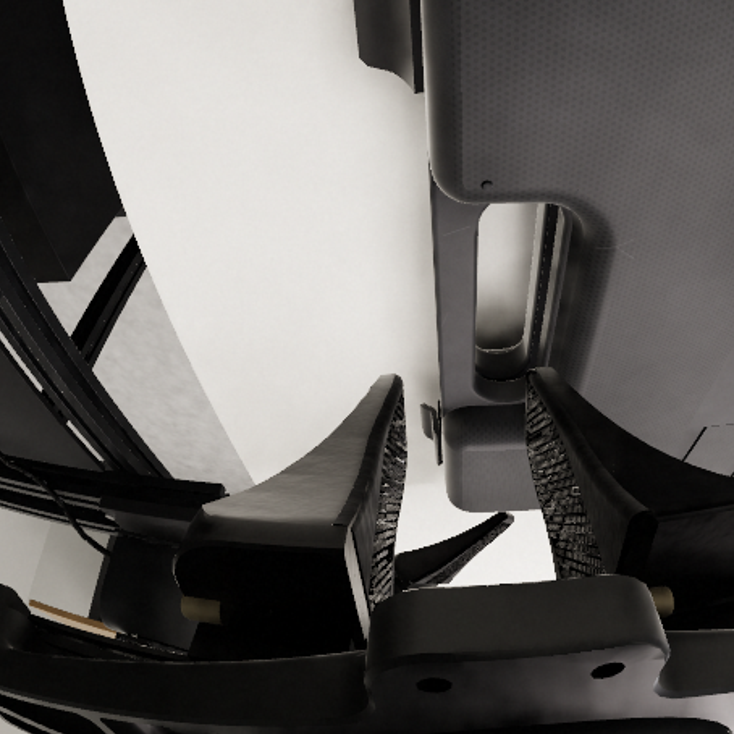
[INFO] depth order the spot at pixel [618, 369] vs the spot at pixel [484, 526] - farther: spot at pixel [484, 526]
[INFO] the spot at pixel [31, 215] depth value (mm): 484
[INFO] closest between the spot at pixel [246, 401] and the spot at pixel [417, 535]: spot at pixel [246, 401]
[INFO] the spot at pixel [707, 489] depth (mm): 59
